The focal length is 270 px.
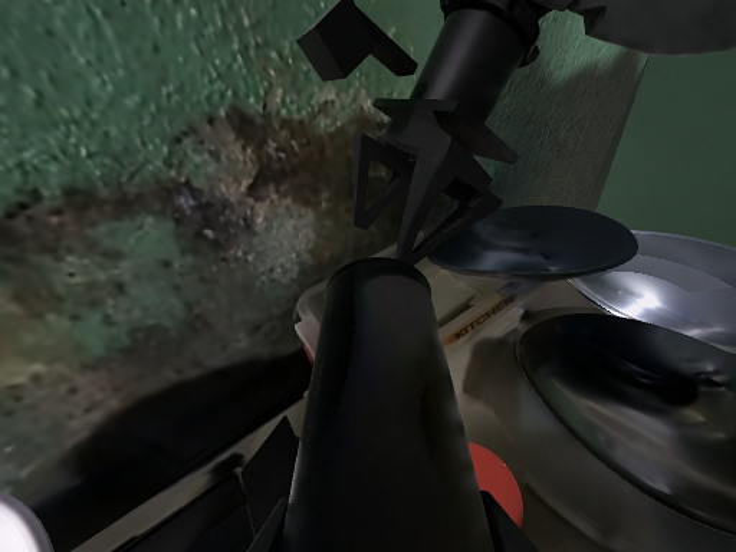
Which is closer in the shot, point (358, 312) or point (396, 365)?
point (396, 365)

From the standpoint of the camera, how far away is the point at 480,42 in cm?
15.9

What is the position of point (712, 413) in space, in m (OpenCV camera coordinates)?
(0.321, 0.128, 0.253)

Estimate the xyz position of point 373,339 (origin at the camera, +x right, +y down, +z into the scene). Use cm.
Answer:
(0.2, 2.6, 11.0)

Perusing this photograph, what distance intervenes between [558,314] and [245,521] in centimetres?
43.6

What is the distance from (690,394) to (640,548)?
159 millimetres

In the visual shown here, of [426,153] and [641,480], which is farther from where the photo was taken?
[641,480]

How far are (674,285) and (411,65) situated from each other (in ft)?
1.619

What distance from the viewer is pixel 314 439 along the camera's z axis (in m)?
0.091

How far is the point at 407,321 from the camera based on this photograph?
0.120m

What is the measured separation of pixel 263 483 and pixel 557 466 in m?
0.258

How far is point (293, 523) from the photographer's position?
0.077 metres

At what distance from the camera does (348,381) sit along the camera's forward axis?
9.9cm

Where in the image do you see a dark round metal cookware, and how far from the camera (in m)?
(600,383), 0.296 m

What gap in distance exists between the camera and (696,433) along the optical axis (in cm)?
24.6

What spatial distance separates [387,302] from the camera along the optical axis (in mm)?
126

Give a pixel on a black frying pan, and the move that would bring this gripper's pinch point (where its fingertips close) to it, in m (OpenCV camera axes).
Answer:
(564, 256), offset (0.236, -0.107, 0.237)

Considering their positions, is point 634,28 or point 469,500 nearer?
point 469,500

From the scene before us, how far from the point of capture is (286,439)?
0.218 meters
